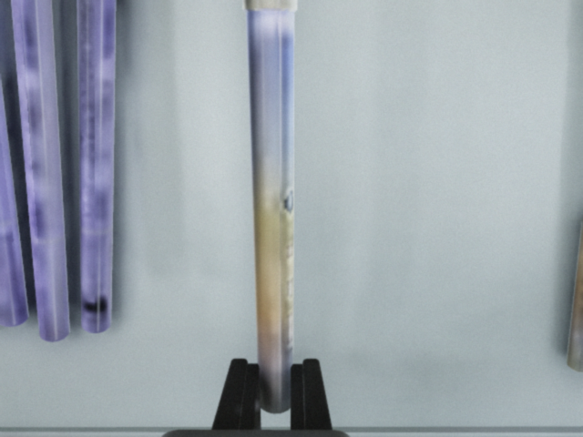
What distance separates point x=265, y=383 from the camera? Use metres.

0.140 metres

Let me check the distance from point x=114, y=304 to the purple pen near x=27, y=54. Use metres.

0.078 metres

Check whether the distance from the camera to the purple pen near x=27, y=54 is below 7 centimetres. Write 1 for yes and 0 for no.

0

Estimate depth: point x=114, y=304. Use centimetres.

17.8 centimetres

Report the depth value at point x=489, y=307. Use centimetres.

17.9 centimetres

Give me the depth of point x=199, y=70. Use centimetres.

15.8 centimetres

